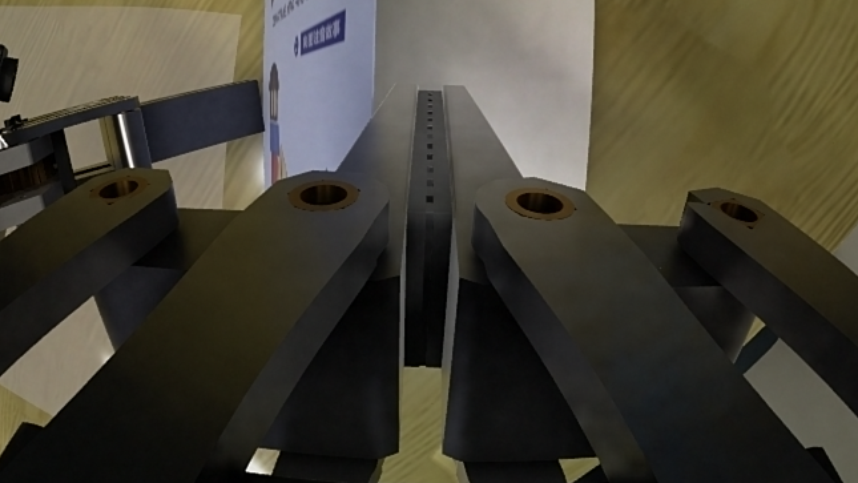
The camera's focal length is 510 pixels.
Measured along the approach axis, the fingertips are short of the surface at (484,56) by 0.116 m.
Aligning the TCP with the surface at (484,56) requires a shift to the right.
